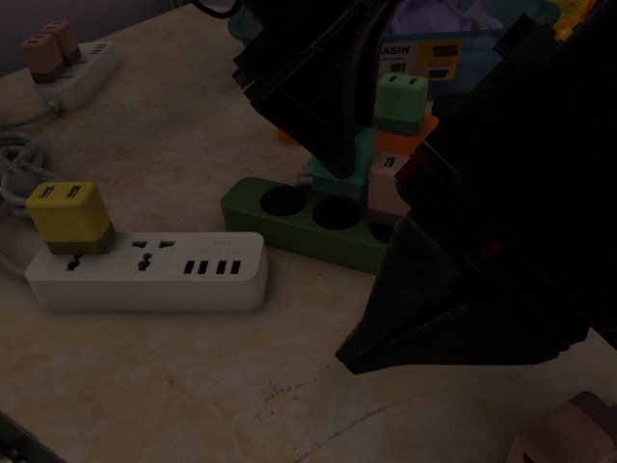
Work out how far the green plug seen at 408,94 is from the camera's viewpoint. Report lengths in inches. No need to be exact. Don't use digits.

seventeen inches

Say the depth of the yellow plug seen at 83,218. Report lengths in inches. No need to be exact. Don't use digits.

twelve inches

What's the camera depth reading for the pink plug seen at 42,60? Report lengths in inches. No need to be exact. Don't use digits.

twenty-two inches

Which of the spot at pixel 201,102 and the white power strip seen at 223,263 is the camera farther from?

the spot at pixel 201,102

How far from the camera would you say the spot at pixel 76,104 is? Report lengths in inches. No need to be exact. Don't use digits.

twenty-three inches

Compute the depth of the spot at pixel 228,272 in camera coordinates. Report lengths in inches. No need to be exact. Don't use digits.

thirteen inches

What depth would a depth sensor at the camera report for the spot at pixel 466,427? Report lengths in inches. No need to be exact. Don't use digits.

ten inches

